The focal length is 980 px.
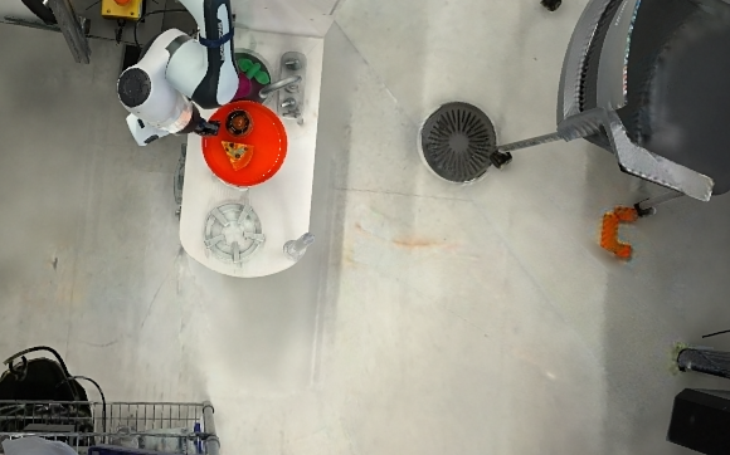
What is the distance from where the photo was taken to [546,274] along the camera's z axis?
9.426ft

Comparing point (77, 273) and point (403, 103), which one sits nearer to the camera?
point (77, 273)

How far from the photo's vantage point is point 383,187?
2.80 meters

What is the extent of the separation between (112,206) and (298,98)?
69.2 centimetres

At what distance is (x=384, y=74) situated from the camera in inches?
110.93

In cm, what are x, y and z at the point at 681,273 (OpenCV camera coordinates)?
(93.2, 13.5, 294.5)

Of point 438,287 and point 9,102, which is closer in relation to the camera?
point 9,102

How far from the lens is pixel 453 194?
283.6 centimetres

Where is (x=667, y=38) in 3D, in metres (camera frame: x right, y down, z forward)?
(0.751, -0.470, 2.466)

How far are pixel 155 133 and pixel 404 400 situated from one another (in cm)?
124.0

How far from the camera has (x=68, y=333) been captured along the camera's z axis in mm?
2632

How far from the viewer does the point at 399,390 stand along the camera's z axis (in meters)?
2.78

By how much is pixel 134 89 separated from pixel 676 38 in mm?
1413

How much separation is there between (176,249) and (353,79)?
0.69 meters

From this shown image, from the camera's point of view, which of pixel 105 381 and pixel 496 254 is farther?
pixel 496 254

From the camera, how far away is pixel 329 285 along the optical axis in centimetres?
276.1

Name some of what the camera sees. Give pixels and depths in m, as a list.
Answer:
- orange red plate (268, 132): 2.107 m
- purple toy (244, 81): 2.298 m

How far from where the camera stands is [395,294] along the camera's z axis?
2793mm
